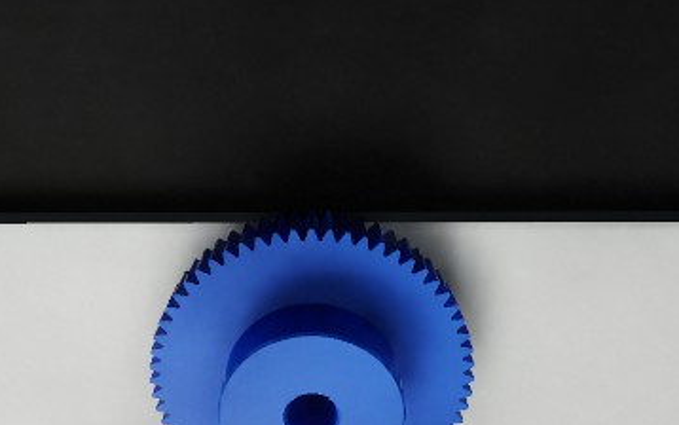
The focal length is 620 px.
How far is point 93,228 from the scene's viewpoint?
0.119 meters

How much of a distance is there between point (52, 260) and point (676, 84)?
4.94 inches

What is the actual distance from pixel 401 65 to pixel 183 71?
0.135 ft

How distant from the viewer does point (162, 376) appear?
4.69 inches

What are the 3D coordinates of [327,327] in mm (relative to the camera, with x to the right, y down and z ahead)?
(-2, 19, 107)

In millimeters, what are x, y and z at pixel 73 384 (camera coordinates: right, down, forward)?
(-56, 36, 131)

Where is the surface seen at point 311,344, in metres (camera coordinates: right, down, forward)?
(-0.005, 0.022, 0.106)

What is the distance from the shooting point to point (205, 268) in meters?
0.114

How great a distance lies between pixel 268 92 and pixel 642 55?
0.071m

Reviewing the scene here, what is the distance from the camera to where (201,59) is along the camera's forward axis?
115mm

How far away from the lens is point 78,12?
0.366 feet

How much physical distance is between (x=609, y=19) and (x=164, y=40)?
0.271ft

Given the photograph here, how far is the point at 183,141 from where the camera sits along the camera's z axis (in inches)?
4.74

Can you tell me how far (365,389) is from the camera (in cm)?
10.9

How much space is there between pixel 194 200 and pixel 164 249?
0.038 ft

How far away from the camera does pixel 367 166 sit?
0.405ft

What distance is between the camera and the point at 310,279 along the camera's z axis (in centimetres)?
11.3
